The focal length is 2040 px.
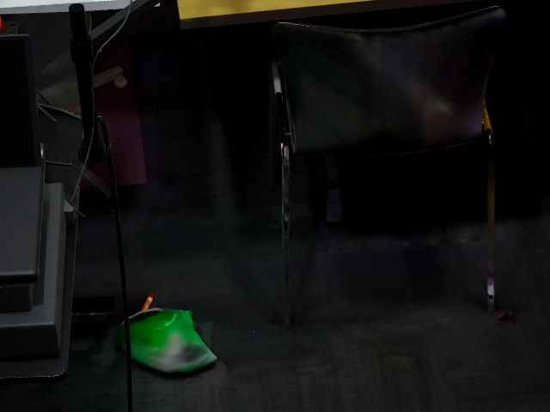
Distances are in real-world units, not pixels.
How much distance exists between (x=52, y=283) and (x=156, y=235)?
4.690 feet

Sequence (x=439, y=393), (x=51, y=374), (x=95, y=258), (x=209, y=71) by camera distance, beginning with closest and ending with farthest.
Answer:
(x=51, y=374)
(x=439, y=393)
(x=95, y=258)
(x=209, y=71)

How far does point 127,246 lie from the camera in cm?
484.3

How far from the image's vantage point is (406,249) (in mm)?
4815

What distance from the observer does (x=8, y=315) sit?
11.123 ft

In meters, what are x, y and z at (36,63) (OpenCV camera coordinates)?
(-0.471, -0.281, 4.026)

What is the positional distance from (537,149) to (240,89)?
2.579 ft

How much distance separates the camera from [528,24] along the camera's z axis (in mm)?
5443

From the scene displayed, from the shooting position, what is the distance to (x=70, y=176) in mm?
3773

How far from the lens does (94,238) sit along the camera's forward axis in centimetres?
486.8

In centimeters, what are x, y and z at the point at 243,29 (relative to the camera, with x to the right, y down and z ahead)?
(-8.4, -47.3, 545.5)

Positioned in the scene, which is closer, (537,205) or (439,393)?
(439,393)

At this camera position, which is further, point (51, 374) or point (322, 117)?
point (322, 117)

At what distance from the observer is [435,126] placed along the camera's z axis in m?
4.306

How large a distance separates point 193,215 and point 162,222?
78mm

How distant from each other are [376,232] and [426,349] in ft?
1.312

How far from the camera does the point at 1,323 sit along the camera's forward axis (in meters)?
3.377
